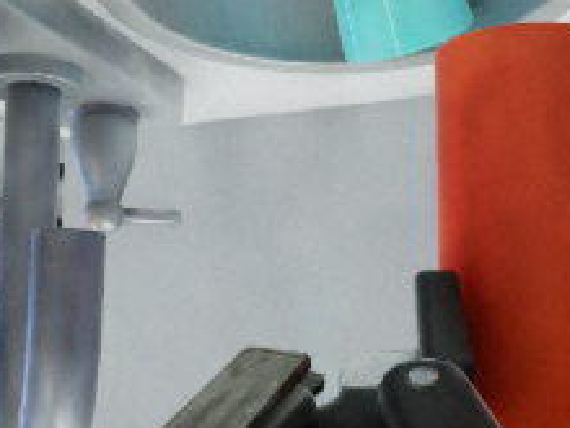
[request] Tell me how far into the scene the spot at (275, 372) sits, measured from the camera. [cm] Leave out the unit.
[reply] 11.6
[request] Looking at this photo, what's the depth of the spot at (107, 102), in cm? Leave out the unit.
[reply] 38.1
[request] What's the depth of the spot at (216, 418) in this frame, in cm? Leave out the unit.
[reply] 10.7
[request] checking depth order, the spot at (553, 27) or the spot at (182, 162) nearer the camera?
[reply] spot at (553, 27)
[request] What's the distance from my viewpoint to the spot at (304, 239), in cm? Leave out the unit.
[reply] 43.2
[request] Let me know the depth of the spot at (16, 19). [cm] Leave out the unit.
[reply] 30.0
